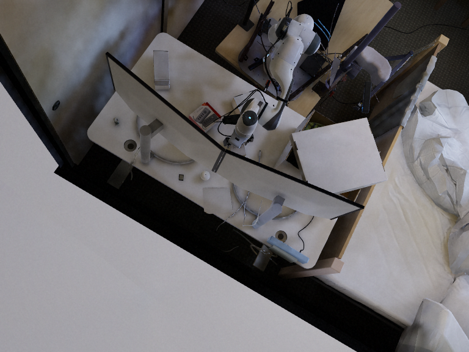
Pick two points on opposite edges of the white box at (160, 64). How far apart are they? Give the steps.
True size ≈ 18.2 cm
Opposite edges: (160, 50), (161, 84)
Size in pixels = sqrt((161 - 160)^2 + (84 - 50)^2) = 34 px
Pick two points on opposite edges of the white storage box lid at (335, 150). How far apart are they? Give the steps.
True size ≈ 33.3 cm
Opposite edges: (329, 125), (347, 191)
Size in pixels = sqrt((347 - 329)^2 + (191 - 125)^2) = 68 px
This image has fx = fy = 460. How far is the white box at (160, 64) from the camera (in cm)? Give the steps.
Distance = focal length * true size / size in pixels = 460 * 18.2 / 34 = 246.2 cm
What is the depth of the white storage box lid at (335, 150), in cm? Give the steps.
Distance = focal length * true size / size in pixels = 460 * 33.3 / 68 = 225.3 cm
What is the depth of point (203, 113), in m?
2.385
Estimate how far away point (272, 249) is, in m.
2.320
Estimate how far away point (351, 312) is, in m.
3.252
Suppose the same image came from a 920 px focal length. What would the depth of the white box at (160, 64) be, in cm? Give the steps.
Distance = focal length * true size / size in pixels = 920 * 18.2 / 34 = 492.5 cm
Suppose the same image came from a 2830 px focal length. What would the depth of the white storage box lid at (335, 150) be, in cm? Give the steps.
Distance = focal length * true size / size in pixels = 2830 * 33.3 / 68 = 1385.9 cm
